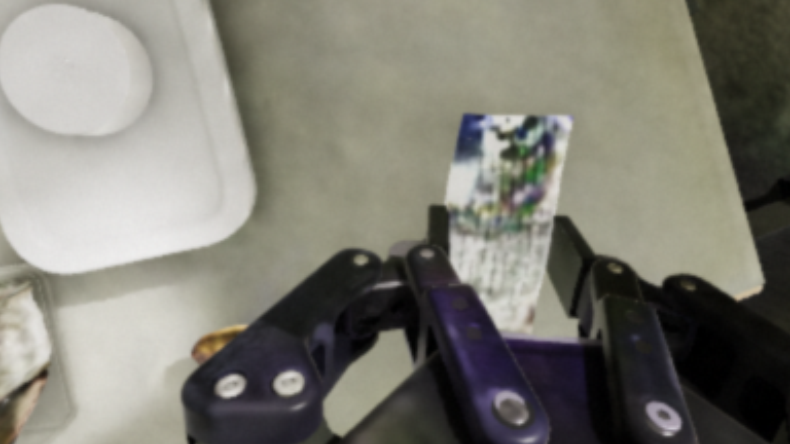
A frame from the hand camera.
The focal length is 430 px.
left-right and up-down from the tool axis to the white rounded-rectangular container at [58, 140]:
left 7 inches, up 1 inch
viewer distance to the white rounded-rectangular container:
7 inches
